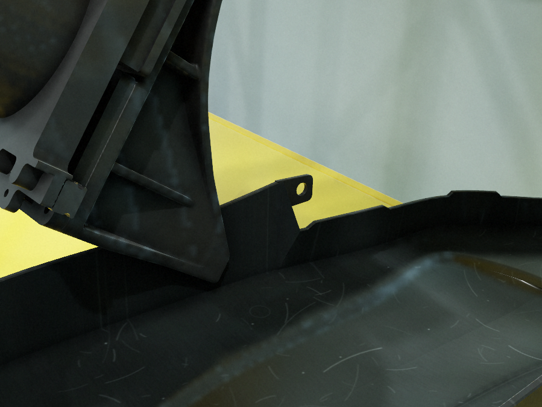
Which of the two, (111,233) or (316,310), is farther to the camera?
(316,310)

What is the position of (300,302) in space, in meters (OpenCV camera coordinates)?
(0.012, 0.039, 0.275)

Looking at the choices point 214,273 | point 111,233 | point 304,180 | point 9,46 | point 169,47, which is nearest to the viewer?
point 9,46

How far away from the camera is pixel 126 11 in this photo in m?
0.185

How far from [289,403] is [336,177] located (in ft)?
1.586

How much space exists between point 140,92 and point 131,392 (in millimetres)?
95

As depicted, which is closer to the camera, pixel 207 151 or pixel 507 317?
pixel 207 151

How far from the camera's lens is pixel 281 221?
0.936ft

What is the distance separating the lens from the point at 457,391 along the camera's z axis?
0.762 feet

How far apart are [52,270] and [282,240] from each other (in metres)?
0.097

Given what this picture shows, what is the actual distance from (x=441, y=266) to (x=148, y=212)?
143 mm

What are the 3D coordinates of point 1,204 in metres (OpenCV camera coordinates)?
(-0.075, 0.000, 0.195)

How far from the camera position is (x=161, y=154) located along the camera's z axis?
0.234 metres

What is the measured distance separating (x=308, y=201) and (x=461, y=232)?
0.306m

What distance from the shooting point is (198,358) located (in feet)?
0.789

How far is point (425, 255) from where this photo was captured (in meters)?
0.315

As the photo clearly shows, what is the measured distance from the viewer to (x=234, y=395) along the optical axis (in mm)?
230

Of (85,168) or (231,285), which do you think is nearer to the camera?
(85,168)

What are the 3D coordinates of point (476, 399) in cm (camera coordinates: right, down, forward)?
(6.6, 6.3, 22.2)

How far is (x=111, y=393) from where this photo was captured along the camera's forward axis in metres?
0.222

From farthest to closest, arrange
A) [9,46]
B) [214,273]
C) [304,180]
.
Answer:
[304,180] → [214,273] → [9,46]

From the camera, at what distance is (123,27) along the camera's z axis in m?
0.186

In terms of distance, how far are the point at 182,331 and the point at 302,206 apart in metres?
0.382
